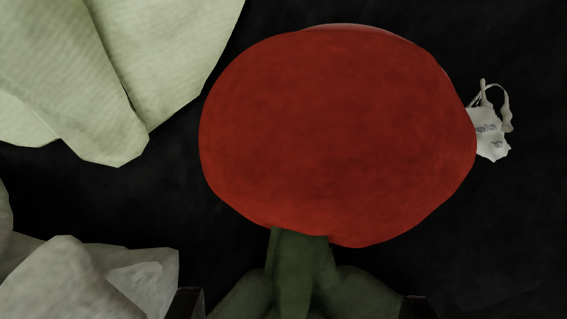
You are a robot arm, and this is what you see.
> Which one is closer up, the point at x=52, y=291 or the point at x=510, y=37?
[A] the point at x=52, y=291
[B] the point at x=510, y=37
A
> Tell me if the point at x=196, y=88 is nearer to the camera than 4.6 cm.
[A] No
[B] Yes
A
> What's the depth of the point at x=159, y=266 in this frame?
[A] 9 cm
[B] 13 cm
B
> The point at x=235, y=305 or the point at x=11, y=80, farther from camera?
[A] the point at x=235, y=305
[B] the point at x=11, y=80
A
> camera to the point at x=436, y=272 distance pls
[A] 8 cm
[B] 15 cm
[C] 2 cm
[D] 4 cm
B
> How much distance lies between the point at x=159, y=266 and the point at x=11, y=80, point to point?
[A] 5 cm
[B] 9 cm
B
